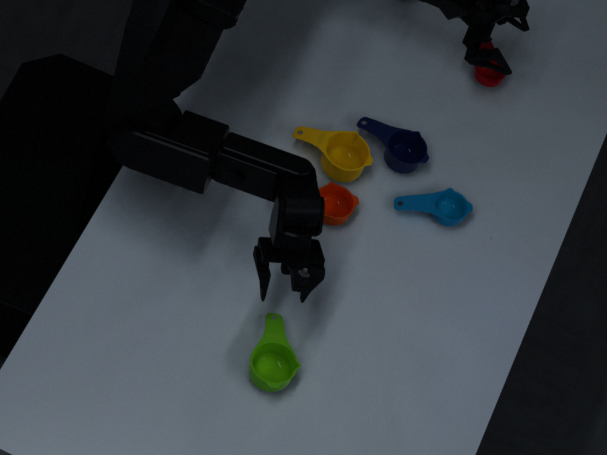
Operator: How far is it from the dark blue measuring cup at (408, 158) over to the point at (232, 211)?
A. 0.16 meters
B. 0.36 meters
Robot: B. 0.36 meters
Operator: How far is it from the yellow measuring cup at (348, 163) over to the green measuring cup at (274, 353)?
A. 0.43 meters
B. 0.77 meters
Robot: A. 0.43 meters
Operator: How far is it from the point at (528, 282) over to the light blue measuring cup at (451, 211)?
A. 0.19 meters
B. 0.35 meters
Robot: A. 0.19 meters
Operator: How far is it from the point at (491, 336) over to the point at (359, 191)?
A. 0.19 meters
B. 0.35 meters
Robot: B. 0.35 meters
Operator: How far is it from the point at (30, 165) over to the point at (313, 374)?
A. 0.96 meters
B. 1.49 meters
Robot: A. 0.96 meters
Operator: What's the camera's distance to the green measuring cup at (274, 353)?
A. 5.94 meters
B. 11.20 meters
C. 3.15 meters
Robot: C. 3.15 meters
